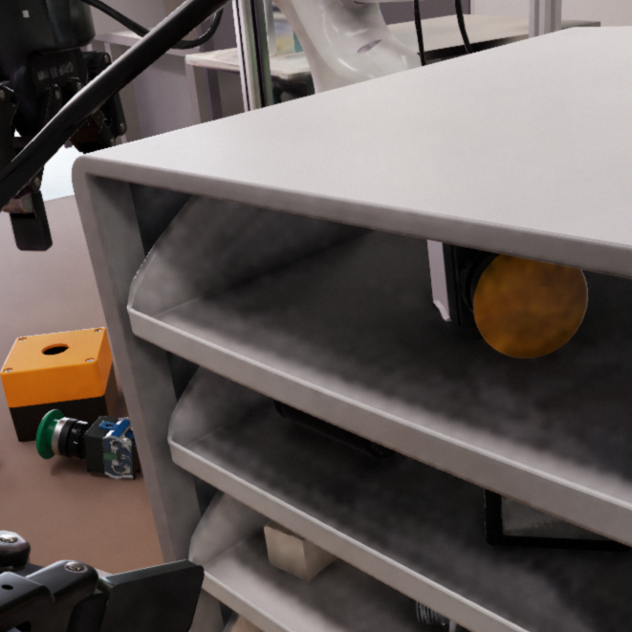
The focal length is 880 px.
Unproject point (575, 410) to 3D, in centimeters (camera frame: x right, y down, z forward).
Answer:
(8.1, 3.0, 27.3)

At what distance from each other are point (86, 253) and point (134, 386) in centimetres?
81.9

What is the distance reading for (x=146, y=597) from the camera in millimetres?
231

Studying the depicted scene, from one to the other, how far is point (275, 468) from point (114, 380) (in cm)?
42.2

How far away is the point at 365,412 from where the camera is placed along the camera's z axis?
10.69 inches

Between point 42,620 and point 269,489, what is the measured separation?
182 mm

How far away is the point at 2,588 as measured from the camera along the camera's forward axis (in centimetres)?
18.6

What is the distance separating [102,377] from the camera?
2.359 ft

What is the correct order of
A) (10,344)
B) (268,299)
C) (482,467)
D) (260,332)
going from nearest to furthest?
(482,467)
(260,332)
(268,299)
(10,344)

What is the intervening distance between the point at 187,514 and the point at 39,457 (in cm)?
32.3

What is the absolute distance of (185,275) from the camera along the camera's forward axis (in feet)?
1.26

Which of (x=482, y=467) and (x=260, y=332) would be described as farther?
(x=260, y=332)

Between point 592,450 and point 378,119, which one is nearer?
point 592,450

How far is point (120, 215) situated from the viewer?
1.188 ft

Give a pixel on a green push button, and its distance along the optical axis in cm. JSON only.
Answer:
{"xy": [113, 460], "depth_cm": 65.4}

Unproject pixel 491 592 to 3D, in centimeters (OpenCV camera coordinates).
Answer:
(6.0, 9.4, 29.8)

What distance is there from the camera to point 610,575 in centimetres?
29.8

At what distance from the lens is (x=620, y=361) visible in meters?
0.30
